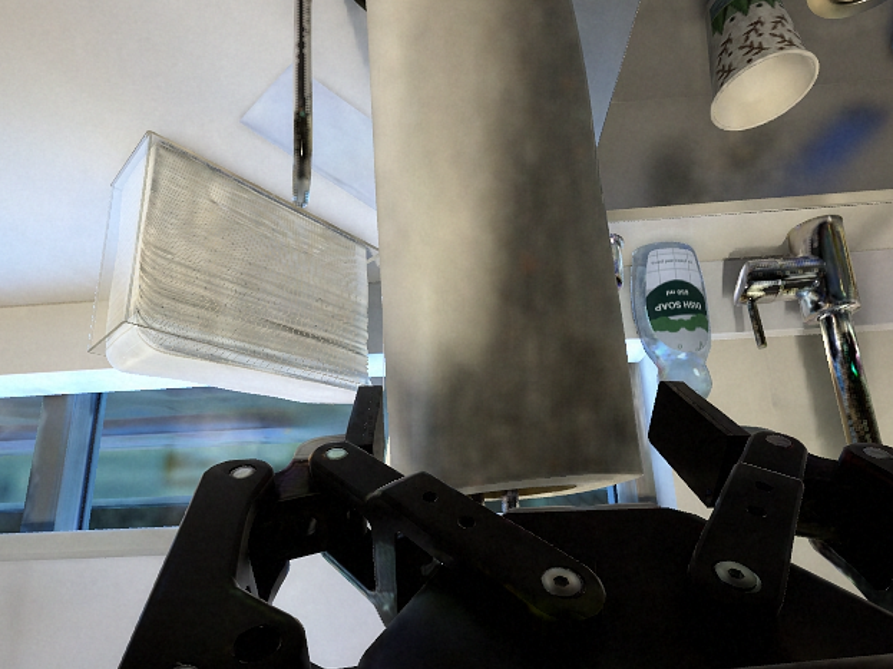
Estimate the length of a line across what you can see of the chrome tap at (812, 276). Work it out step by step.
Physical span ~ 11.2 cm
Edge pixels: (800, 223), (821, 316)
Apparent span = sqrt((821 - 800)**2 + (316 - 223)**2) = 95 px
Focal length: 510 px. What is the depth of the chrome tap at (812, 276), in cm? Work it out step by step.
Distance from the camera = focal length * physical span / apparent span = 510 * 11.2 / 95 = 60.1 cm
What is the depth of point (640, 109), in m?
0.609
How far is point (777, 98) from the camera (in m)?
0.505
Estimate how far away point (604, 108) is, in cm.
41.5
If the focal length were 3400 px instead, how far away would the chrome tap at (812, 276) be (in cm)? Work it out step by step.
Distance from the camera = focal length * physical span / apparent span = 3400 * 11.2 / 95 = 400.8 cm
